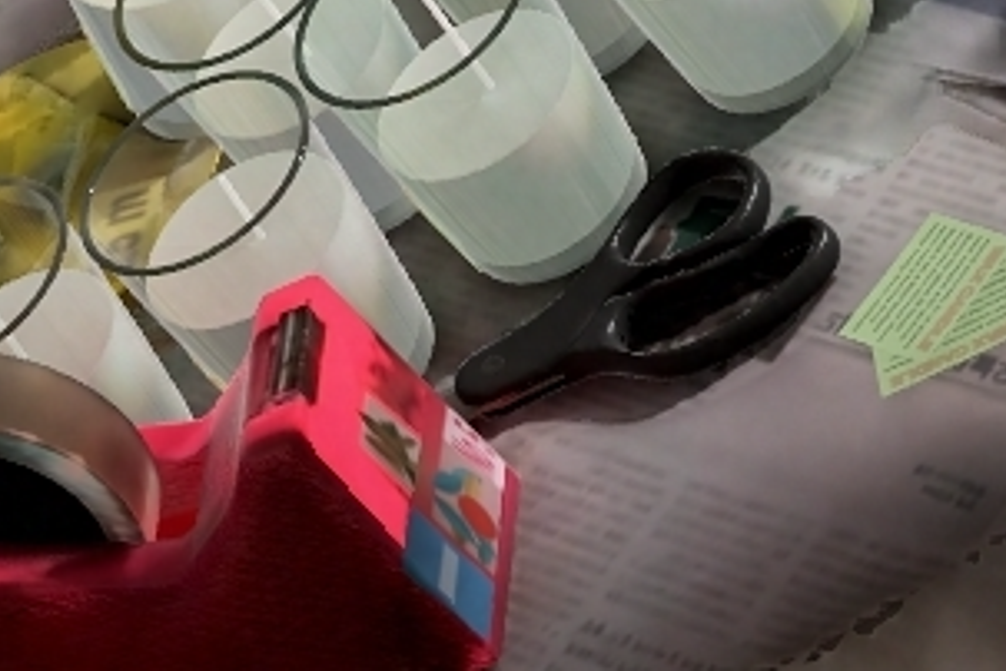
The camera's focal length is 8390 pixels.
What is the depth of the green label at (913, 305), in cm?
228.8
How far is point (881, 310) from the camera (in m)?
2.15
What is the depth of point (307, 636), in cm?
213.4
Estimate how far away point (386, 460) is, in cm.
212.1
